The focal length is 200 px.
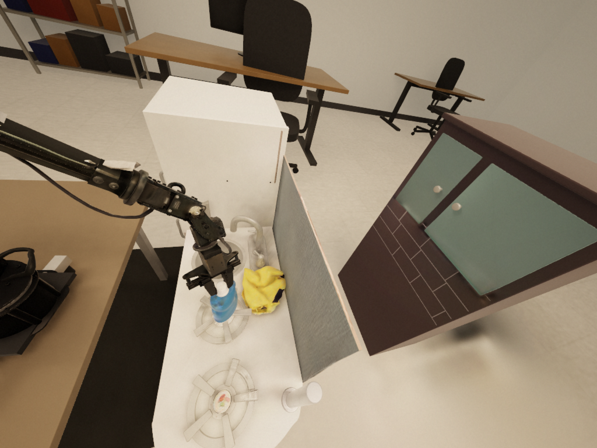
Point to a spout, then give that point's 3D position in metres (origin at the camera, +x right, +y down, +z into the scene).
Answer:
(249, 220), at (-0.137, -0.009, 0.542)

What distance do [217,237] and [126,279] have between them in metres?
1.016

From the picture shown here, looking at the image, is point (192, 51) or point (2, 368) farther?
point (192, 51)

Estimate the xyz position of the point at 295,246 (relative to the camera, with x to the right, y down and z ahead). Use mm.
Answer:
(-8, 54, 469)

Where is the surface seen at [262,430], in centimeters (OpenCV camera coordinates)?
(-7.2, 40.9, 38.8)

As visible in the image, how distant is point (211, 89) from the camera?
1.897 feet

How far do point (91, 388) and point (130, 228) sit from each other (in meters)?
0.690

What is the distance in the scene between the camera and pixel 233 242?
0.670 meters

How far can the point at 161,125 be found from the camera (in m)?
0.428

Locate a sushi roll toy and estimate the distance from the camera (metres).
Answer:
[224, 399], 0.380 metres

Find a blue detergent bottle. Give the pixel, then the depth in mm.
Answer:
(223,304), 387 mm

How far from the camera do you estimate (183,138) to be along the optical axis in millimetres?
458

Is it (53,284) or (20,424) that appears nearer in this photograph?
(20,424)

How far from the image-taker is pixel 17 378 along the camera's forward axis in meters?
0.306

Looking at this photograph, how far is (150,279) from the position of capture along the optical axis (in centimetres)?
101.0

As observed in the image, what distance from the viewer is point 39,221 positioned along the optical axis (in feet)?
1.586

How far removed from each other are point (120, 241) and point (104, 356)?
0.649m

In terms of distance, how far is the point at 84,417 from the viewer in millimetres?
665

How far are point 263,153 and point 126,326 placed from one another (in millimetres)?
974

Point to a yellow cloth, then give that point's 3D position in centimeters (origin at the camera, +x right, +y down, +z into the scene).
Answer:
[258, 284], at (-11.3, 17.2, 55.2)

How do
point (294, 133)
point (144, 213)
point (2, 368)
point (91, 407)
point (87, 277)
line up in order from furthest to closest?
point (294, 133)
point (91, 407)
point (87, 277)
point (2, 368)
point (144, 213)
